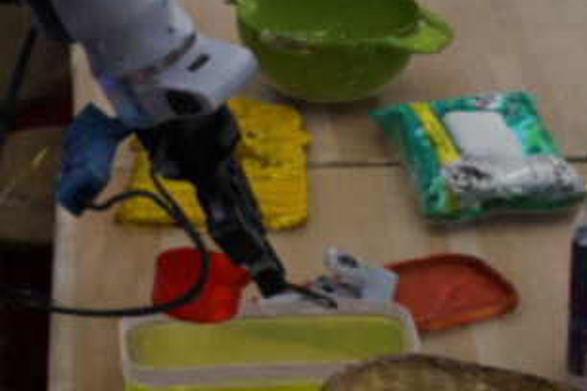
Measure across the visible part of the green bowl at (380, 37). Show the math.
Real span ≈ 21.4 cm
Edge pixels: (240, 38), (452, 38)
Span in pixels = 452 - 240 = 212 px
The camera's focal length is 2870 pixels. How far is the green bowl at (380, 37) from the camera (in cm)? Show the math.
Depth = focal length × real span / span in pixels = 2870 × 21.4 / 212 = 289.7 cm
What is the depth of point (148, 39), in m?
2.178
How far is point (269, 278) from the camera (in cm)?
228.9
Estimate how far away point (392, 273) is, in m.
2.545
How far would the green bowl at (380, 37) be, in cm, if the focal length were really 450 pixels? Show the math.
Depth = focal length × real span / span in pixels = 450 × 21.4 / 212 = 45.4 cm
